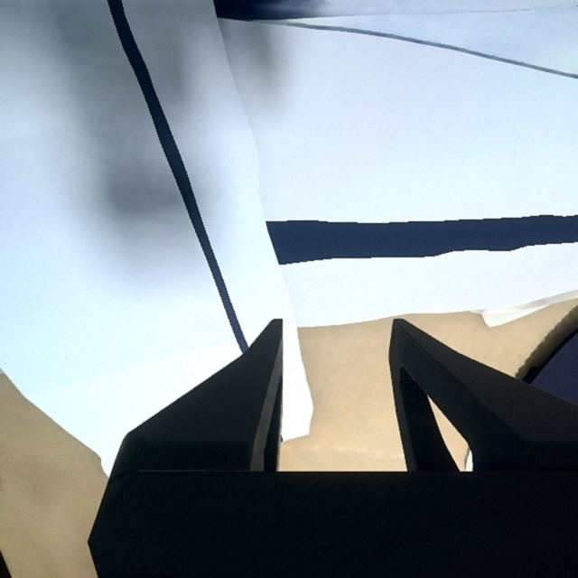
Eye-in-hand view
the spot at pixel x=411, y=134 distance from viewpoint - 22.5 centimeters
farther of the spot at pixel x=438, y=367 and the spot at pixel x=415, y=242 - The spot at pixel x=415, y=242
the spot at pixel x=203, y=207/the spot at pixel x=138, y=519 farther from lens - The spot at pixel x=203, y=207
